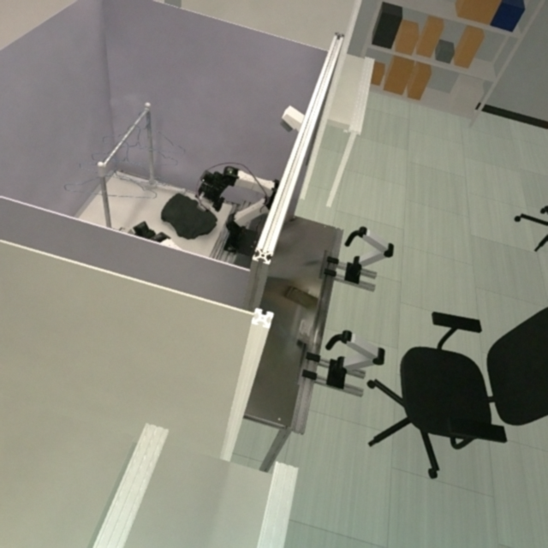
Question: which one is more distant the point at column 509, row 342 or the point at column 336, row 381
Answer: the point at column 509, row 342

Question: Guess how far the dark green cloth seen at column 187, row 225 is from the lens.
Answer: 2.33 m

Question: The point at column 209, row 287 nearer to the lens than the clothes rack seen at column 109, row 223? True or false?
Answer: true

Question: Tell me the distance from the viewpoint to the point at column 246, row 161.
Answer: 2.37 m

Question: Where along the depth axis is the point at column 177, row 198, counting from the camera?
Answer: 2.39 m

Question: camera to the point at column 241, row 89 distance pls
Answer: 2.08 m

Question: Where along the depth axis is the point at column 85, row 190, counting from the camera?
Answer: 2.32 m

